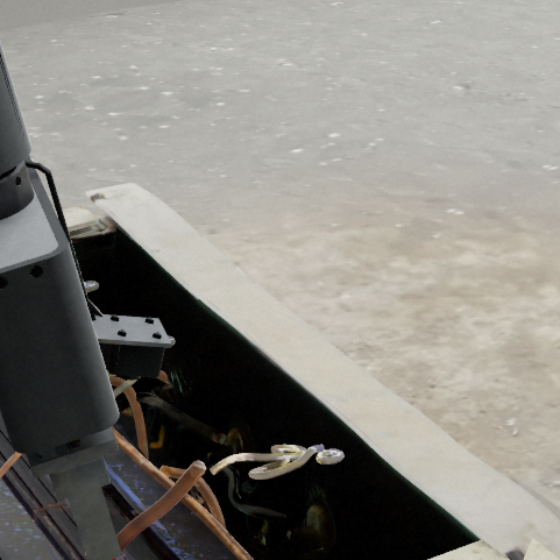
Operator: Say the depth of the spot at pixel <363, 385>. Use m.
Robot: 1.2 meters
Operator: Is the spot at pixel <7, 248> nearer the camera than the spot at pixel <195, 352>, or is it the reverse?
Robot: The spot at pixel <7, 248>
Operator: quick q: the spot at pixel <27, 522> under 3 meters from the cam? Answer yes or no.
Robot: Yes
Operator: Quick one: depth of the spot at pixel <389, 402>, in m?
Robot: 1.2 meters
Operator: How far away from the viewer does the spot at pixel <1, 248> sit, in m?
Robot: 0.8 meters
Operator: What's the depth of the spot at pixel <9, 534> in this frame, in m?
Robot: 1.3 meters
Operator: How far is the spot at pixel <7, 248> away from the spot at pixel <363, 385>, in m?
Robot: 0.5 meters
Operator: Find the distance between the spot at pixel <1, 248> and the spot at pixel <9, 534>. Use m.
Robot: 0.6 meters
